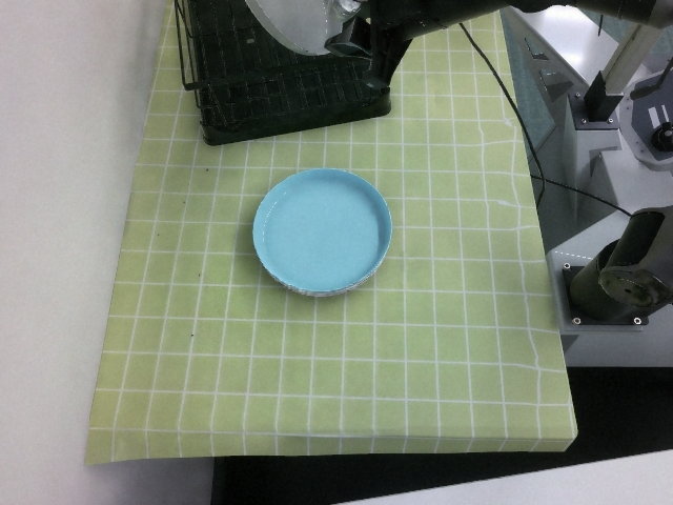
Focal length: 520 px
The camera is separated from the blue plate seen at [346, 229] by 71 centimetres.
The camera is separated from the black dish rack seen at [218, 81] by 68 centimetres.
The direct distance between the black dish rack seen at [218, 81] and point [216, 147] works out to 13 centimetres.
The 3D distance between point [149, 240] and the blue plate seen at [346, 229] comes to 28 centimetres.
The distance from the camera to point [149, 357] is 66 centimetres.
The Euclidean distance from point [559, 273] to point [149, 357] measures 55 centimetres.
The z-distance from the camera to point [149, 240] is 73 centimetres.
